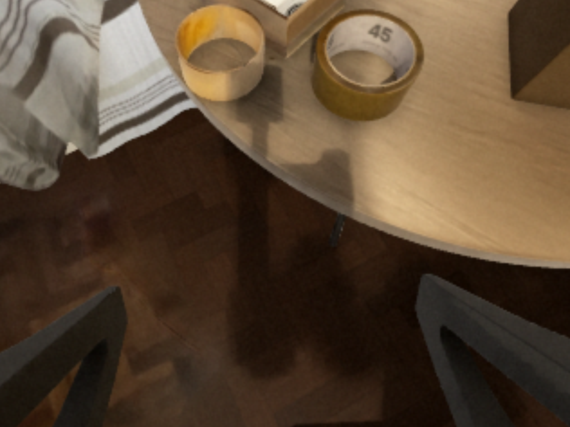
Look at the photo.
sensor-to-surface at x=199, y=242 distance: 1.076 metres
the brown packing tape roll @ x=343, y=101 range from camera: 0.325 metres
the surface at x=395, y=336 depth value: 1.041 metres
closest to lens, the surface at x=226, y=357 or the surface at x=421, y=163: The surface at x=421, y=163
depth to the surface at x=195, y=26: 0.337 metres
